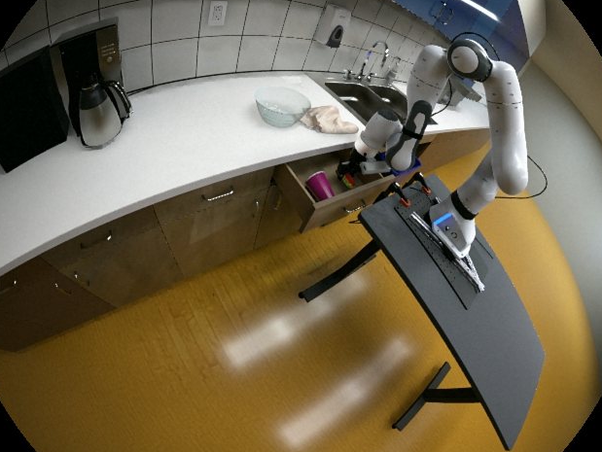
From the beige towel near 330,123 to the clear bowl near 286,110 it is 181 millimeters.
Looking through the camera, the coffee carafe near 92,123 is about 470 millimeters away.
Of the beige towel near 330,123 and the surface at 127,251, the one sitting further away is the beige towel near 330,123.
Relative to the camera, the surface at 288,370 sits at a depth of 1151 millimeters.
